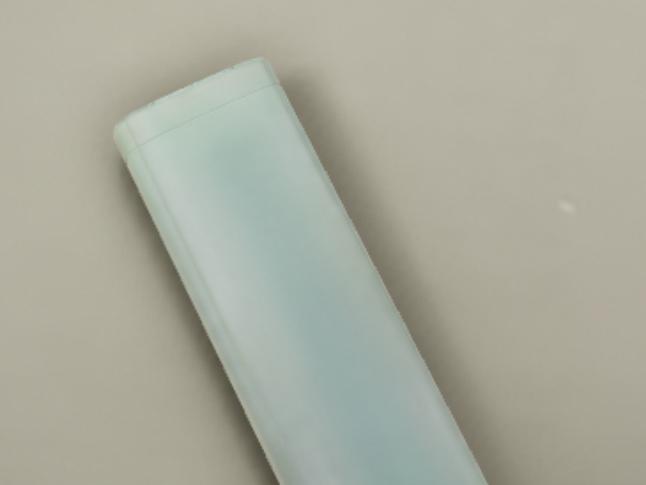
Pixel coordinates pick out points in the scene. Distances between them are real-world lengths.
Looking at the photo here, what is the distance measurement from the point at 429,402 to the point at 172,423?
3.9 centimetres

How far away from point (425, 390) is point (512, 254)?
0.034m

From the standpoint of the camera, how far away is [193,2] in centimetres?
17.2

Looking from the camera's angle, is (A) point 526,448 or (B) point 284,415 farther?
(A) point 526,448

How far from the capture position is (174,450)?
165 mm

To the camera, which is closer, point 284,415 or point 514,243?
point 284,415

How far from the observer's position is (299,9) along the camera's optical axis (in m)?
0.176

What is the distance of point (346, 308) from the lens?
0.154 metres

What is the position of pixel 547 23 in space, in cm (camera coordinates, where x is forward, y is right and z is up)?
(18.5, 3.8, 3.7)

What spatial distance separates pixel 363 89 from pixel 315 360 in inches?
1.91

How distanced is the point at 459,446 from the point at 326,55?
6.5 centimetres

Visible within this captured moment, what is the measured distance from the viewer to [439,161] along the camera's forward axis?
178mm

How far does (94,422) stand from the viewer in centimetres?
16.3

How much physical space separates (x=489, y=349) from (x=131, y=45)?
0.244ft

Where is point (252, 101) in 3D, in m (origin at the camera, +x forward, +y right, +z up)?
(0.156, -0.010, 0.020)

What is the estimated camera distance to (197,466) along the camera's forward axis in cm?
16.5

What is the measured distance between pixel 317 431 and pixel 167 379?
0.090 ft

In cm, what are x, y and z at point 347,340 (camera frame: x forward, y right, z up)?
(15.3, 0.3, -1.4)

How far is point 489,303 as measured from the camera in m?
0.178

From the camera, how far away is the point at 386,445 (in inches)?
6.00
